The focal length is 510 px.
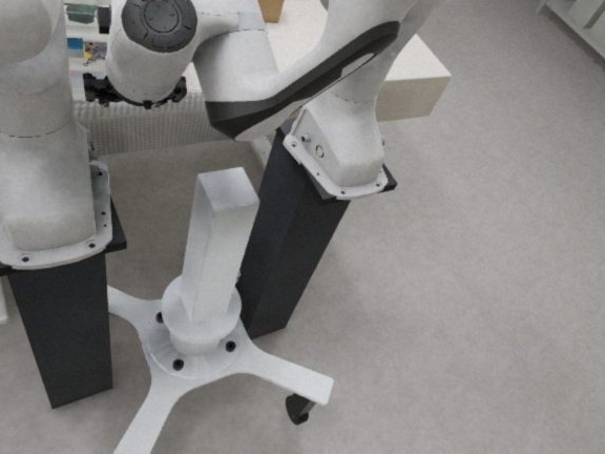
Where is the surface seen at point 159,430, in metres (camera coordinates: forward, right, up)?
(1.104, -0.304, -0.434)

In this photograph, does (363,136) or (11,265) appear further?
(363,136)

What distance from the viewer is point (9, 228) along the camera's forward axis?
660mm

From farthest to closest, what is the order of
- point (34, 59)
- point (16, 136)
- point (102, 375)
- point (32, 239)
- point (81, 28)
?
point (102, 375) > point (81, 28) > point (32, 239) > point (16, 136) > point (34, 59)

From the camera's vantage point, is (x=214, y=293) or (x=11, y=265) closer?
(x=11, y=265)

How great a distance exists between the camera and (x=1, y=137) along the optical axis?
63.4 centimetres

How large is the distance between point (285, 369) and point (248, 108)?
0.837 meters

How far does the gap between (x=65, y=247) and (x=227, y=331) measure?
474 mm

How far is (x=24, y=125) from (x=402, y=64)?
91.5 cm

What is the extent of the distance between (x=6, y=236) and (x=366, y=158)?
0.556m

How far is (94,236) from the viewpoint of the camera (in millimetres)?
727

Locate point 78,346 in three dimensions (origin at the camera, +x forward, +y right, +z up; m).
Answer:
(1.081, -0.462, -0.246)

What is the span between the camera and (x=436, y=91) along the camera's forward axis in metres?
1.331

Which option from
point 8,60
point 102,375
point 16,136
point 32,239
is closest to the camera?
point 8,60

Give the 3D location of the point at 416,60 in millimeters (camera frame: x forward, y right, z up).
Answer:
(1297, 296, 432)

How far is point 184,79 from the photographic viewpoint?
2.482ft

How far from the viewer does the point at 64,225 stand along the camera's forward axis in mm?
680

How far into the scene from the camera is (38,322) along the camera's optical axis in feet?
3.096

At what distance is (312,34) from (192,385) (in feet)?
2.879

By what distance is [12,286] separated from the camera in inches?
32.66

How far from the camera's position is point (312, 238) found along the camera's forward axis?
3.803 ft

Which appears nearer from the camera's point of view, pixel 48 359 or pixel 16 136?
pixel 16 136

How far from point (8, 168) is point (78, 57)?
0.295m
